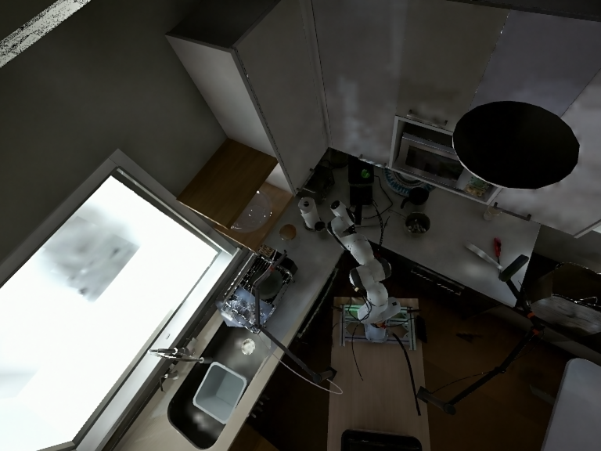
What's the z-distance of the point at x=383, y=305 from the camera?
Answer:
Approximately 1.45 m
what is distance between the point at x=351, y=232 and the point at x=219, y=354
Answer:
Approximately 1.34 m
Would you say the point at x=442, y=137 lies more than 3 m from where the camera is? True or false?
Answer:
False
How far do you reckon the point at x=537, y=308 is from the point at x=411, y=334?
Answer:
Approximately 0.92 m
